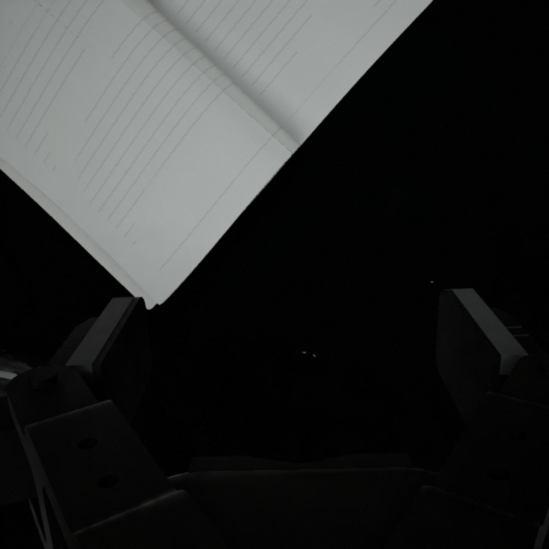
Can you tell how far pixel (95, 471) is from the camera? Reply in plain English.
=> Estimated at 74 mm.
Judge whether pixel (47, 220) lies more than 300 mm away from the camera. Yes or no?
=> Yes.
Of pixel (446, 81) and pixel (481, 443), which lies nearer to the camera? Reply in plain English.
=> The nearer one is pixel (481, 443).
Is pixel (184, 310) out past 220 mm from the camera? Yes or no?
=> Yes.
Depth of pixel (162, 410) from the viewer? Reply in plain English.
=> Roughly 428 mm from the viewpoint.
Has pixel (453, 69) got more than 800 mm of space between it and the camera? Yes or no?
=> No.
